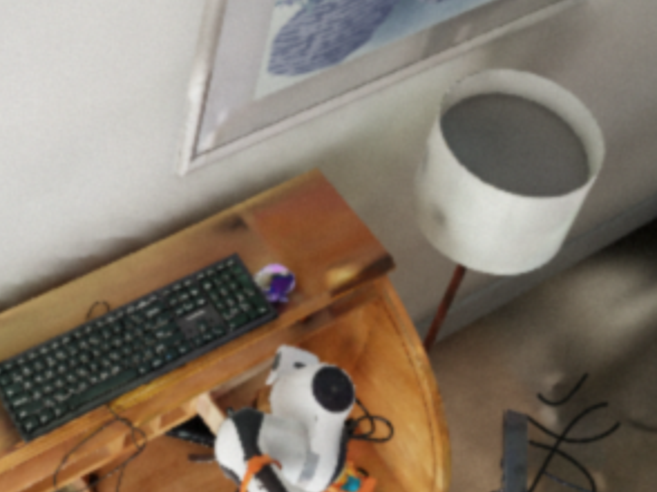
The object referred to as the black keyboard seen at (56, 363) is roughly 0.4 m long.
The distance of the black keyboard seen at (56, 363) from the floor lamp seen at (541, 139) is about 1.0 m.
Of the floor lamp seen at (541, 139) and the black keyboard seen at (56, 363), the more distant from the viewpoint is the floor lamp.
